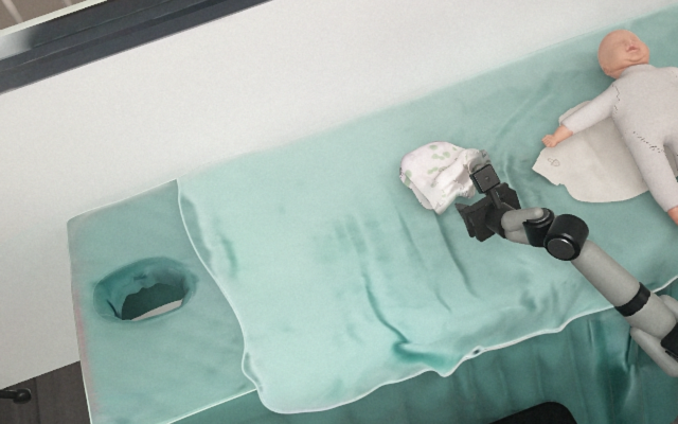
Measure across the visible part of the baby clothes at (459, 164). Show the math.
Physical span ≈ 18.2 cm
Edge pixels: (412, 190), (486, 150)
Span in pixels = √((486 − 412)² + (190 − 150)²) = 84 px
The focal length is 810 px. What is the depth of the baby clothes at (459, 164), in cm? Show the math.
Distance from the camera = focal length × physical span ÷ span in pixels = 810 × 18.2 ÷ 84 = 175.5 cm
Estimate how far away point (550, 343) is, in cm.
167.3
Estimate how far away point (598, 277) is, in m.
1.386
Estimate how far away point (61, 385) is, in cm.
236.9
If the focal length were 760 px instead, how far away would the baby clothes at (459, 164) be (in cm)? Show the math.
Distance from the camera = focal length × physical span ÷ span in pixels = 760 × 18.2 ÷ 84 = 164.7 cm
